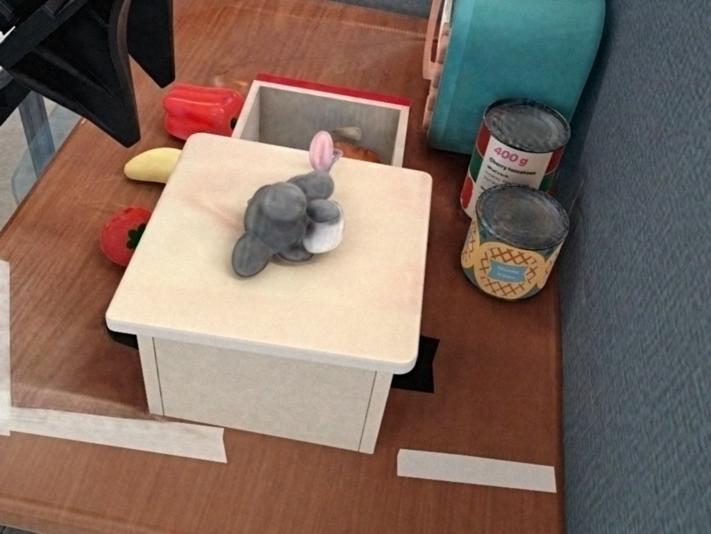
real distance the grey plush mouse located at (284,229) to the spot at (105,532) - 18.8 centimeters.
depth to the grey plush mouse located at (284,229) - 37.8 centimeters.
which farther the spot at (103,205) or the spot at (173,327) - The spot at (103,205).
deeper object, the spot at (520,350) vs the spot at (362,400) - The spot at (520,350).
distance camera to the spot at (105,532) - 40.0 centimeters.
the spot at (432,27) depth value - 63.1 centimeters.
